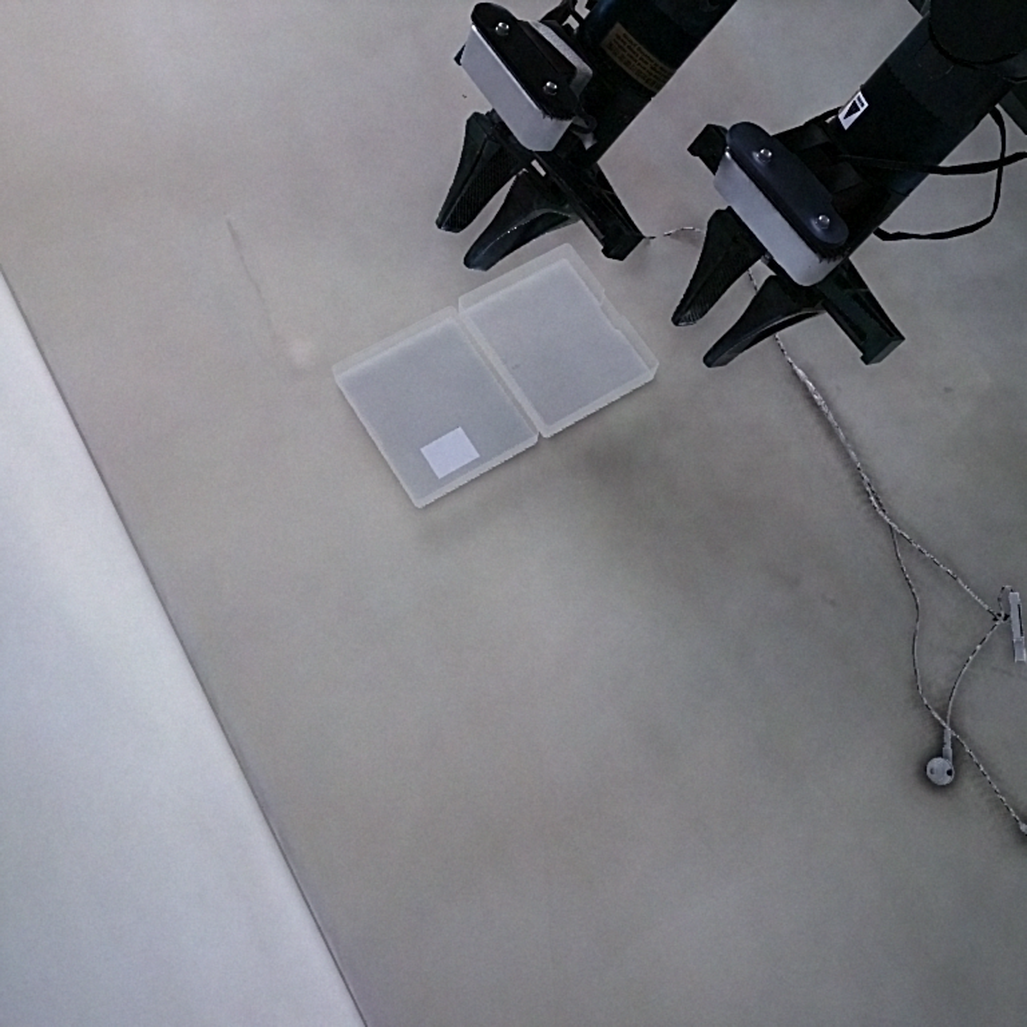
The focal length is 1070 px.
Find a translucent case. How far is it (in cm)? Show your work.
Position in the image: (500, 396)
Edge pixels: (373, 438), (612, 306)
Span in the image = √((612 - 373)² + (438 - 306)²) = 273 px
True span ≈ 18.4 cm
Depth = focal length × true span / span in the image = 1070 × 18.4 / 273 = 72.1 cm
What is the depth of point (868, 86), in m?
0.540
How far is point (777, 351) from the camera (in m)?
0.723
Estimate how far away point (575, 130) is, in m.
0.555
